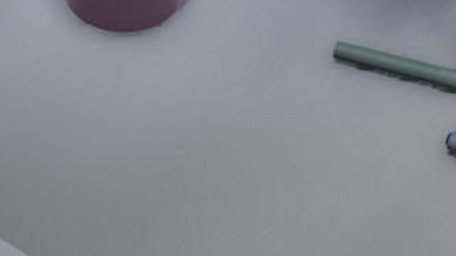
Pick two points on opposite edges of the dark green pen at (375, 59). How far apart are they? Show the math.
Physical span ≈ 7.6 cm
Edge pixels: (333, 49), (437, 75)
Apparent span = √((437 − 333)² + (75 − 49)²) = 107 px
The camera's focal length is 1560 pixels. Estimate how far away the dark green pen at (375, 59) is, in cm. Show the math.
Depth = focal length × physical span / apparent span = 1560 × 7.6 / 107 = 110.8 cm
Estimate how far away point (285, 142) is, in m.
1.064
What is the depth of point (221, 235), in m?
1.009
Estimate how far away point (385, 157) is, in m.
1.068
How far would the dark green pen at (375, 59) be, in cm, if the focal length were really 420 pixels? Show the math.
Depth = focal length × physical span / apparent span = 420 × 7.6 / 107 = 29.8 cm
